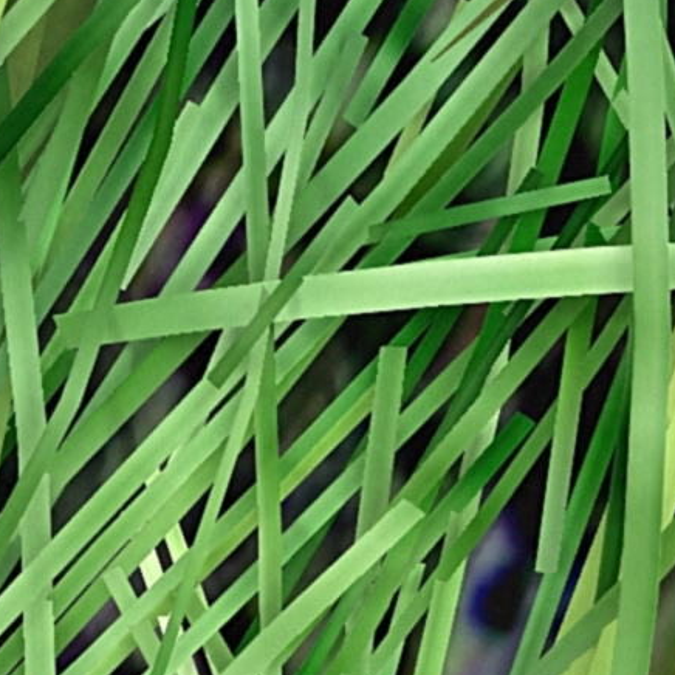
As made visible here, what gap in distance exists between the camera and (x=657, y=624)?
240 mm

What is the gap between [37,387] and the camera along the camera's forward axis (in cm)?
23.8

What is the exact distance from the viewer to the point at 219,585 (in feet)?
0.829

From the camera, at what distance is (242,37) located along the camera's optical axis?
0.236 m

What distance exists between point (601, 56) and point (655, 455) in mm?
56

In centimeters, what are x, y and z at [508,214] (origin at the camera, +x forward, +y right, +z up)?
(23.5, 2.2, 1.6)

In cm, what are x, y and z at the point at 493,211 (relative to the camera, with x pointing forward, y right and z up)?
(23.5, 2.0, 1.6)

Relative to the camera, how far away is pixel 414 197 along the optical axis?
0.242 m

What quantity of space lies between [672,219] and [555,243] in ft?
0.052

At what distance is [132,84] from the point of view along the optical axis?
242 millimetres

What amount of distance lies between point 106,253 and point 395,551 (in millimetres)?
55

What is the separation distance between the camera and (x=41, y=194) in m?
0.237

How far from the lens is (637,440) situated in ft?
0.713

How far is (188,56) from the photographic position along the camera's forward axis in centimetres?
24.1

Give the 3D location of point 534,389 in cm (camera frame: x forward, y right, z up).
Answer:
(24.3, 2.6, -0.7)
